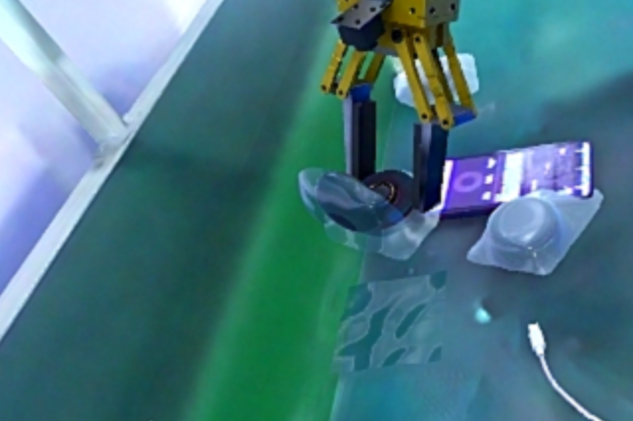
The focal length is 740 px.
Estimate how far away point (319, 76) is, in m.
0.968
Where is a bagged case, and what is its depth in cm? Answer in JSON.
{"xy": [535, 246], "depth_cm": 56.6}
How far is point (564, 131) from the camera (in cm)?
70.6
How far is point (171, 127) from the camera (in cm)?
99.1
